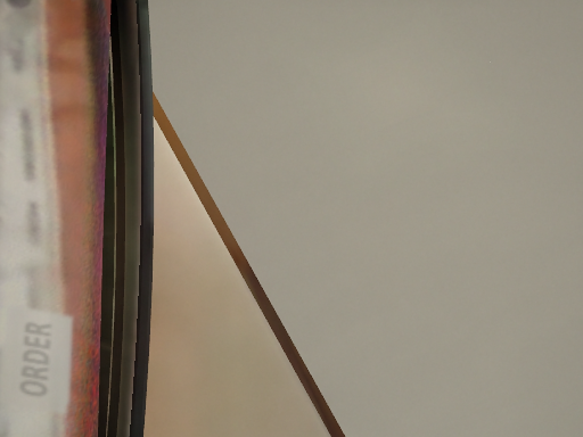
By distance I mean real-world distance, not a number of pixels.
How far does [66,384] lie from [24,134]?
0.080 metres

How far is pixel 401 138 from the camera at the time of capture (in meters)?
1.607

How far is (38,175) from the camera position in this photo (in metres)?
0.434

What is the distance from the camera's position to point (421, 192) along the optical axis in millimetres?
1580

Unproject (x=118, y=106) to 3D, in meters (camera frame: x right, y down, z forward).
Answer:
(-0.051, -0.033, 0.451)

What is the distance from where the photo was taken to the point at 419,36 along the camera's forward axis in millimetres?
1667

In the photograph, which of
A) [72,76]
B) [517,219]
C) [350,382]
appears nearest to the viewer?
[72,76]

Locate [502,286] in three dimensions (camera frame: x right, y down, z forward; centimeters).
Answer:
(21.2, 6.8, 154.3)

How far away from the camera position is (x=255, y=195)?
155.6 centimetres

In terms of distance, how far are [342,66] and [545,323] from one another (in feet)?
1.149

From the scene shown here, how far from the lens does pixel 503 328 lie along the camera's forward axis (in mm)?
1522

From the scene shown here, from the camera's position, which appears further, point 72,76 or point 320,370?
point 320,370

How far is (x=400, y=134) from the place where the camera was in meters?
1.609

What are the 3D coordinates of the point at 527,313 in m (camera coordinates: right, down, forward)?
(0.235, 0.095, 1.532)

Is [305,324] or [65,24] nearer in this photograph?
[65,24]

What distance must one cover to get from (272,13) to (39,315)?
127.1 centimetres

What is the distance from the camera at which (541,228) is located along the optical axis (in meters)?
1.578

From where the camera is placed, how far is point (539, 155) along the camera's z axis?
1.617 meters

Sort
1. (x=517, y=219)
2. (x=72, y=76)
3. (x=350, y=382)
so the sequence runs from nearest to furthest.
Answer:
(x=72, y=76) → (x=350, y=382) → (x=517, y=219)

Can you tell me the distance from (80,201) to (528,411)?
3.654 feet

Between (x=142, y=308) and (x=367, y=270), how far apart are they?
1155 mm

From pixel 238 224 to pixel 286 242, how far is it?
0.051 metres

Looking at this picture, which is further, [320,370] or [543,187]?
[543,187]
